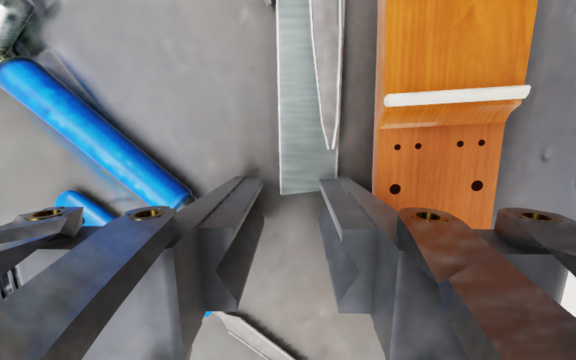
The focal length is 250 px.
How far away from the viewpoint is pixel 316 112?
0.340 ft

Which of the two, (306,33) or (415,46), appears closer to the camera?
(415,46)

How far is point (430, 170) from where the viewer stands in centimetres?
9.0

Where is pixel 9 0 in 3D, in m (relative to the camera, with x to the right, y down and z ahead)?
(-0.102, -0.065, 0.093)

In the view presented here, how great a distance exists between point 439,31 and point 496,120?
0.116 feet

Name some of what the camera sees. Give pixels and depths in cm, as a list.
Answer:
- blue handled file [259, 340]: 12.9 cm

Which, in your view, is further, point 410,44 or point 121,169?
point 121,169

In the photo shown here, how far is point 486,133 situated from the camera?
8.6 centimetres

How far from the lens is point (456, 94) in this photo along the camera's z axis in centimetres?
7.5

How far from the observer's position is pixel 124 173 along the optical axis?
0.333 ft

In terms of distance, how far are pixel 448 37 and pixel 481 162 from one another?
43 millimetres

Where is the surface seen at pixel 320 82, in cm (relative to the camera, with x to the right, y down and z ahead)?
(1.3, -3.8, 9.8)

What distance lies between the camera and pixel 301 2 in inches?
3.72

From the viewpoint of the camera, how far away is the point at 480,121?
84mm

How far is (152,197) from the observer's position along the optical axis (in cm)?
10.3

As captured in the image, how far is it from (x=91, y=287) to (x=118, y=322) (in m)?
0.028

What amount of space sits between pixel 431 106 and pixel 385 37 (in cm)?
2.5
